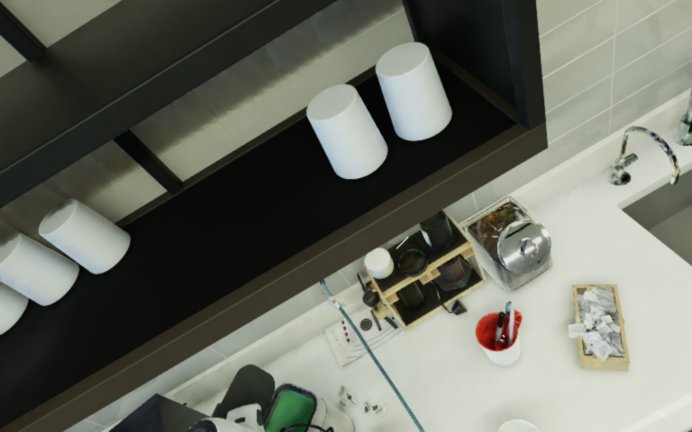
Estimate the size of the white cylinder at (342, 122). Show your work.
Physical size ≈ 13.4 cm
Opposite edges: (325, 89), (369, 174)
Apparent size = √((369 − 325)² + (174 − 89)²) = 96 px
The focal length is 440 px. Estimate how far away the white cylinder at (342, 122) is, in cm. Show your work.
Distance from the camera = focal length × physical size ÷ apparent size = 440 × 13.4 ÷ 96 = 61.4 cm
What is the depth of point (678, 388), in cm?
87.7
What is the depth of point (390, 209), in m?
0.58
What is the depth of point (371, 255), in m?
1.08
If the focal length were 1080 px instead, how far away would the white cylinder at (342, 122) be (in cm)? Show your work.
Distance from the camera = focal length × physical size ÷ apparent size = 1080 × 13.4 ÷ 96 = 150.8 cm
